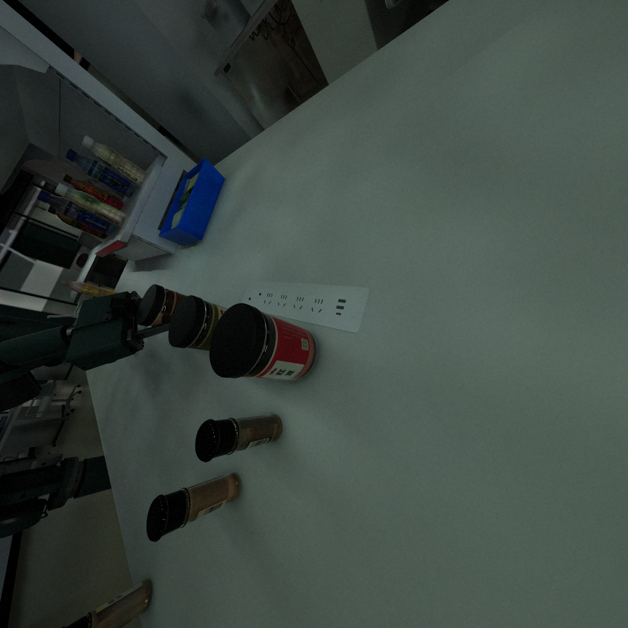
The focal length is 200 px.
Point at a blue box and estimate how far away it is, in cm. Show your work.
Pixel: (196, 213)
Edge pixels: (177, 244), (211, 163)
Apparent size = √((211 - 177)² + (244 - 163)²) = 88 px
Physical size ≈ 31.3 cm
Distance from the camera = focal length · physical size / apparent size = 200 · 31.3 / 88 = 71.1 cm
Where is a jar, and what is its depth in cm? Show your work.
Pixel: (285, 351)
Edge pixels: (275, 378), (291, 322)
Apparent size = √((291 - 275)² + (378 - 322)²) = 58 px
Physical size ≈ 7.6 cm
Distance from the camera = focal length · physical size / apparent size = 200 · 7.6 / 58 = 26.2 cm
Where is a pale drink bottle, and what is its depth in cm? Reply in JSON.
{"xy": [111, 212], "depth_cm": 78.2}
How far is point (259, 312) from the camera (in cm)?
23.1
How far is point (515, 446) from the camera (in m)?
0.17
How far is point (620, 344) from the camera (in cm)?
15.1
